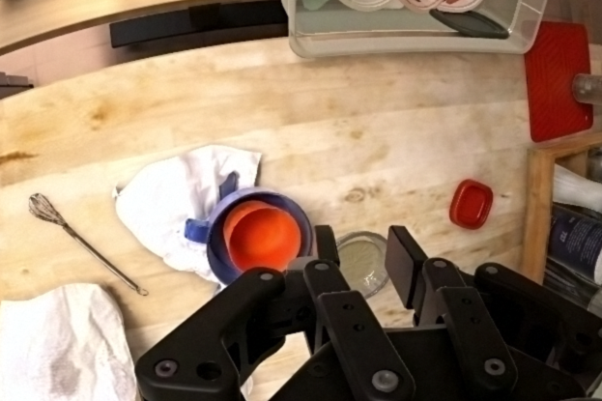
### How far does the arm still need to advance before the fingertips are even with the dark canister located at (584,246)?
~0.211 meters

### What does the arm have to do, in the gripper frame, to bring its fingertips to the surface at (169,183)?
0.152 meters left, 0.022 meters down, 0.203 meters forward

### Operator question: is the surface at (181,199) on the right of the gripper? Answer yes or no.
no

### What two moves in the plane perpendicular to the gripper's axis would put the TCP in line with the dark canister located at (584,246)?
0.379 meters right, 0.114 meters down

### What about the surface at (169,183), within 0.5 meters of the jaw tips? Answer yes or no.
yes

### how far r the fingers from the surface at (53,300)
~0.340 meters

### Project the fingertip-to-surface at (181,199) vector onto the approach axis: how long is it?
~0.204 meters

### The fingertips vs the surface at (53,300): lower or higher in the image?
higher

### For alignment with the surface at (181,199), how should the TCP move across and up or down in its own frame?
0.141 meters left, 0.040 meters down

